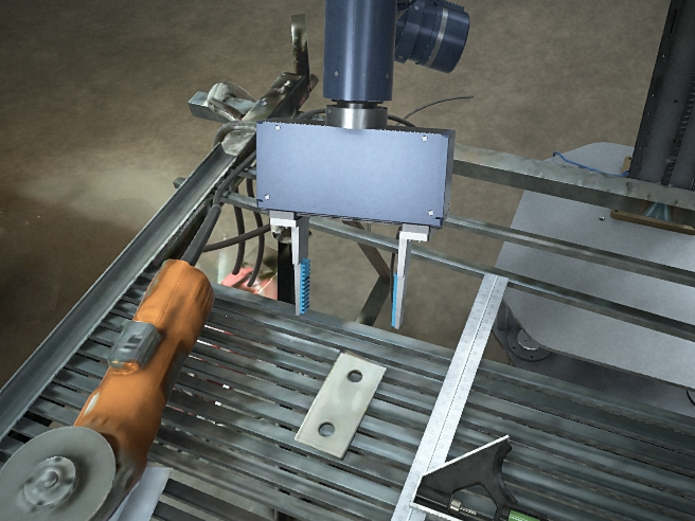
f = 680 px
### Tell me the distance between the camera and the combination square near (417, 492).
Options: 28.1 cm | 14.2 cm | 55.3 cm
55.3 cm

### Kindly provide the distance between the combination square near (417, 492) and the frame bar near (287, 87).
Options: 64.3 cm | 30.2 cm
64.3 cm

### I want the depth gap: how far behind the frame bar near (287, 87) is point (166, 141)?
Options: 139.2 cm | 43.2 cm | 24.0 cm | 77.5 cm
139.2 cm

